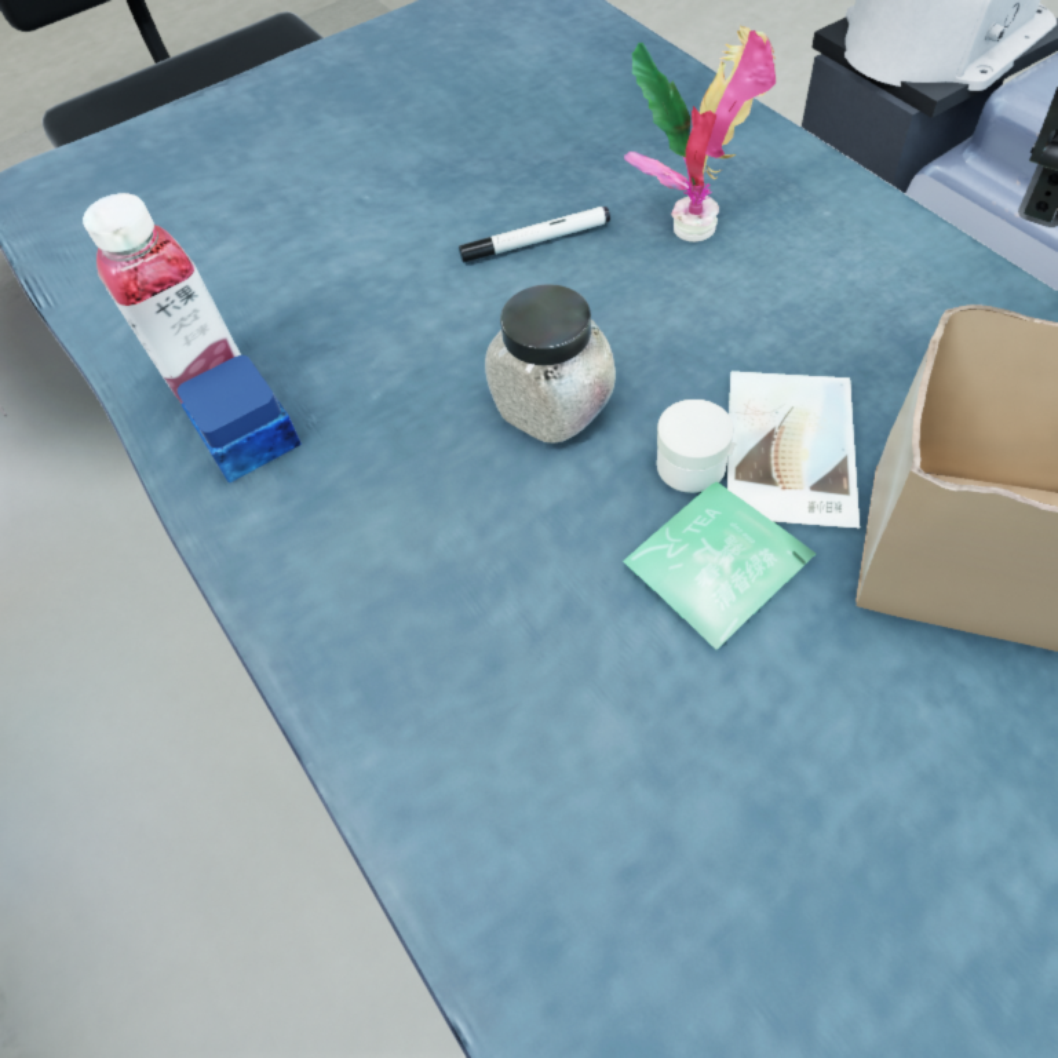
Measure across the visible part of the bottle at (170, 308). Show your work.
Real span ≈ 11.1 cm
Edges: (132, 248), (209, 369)
Apparent span = √((209 - 132)² + (369 - 248)²) = 143 px
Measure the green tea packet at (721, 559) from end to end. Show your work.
Real span ≈ 8.9 cm
Edges: (677, 513), (763, 603)
Apparent span = √((763 - 677)² + (603 - 513)²) = 124 px
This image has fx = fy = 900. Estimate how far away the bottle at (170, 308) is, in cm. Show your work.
Distance from the camera = focal length × real span / apparent span = 900 × 11.1 / 143 = 69.9 cm
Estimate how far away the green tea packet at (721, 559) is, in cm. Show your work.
Distance from the camera = focal length × real span / apparent span = 900 × 8.9 / 124 = 64.6 cm
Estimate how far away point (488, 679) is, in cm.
59.9
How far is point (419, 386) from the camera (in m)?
0.749
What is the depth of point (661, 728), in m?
0.572
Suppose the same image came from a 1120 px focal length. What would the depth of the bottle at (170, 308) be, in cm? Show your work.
Distance from the camera = focal length × real span / apparent span = 1120 × 11.1 / 143 = 86.9 cm
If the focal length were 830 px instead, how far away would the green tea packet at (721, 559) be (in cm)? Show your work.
Distance from the camera = focal length × real span / apparent span = 830 × 8.9 / 124 = 59.6 cm
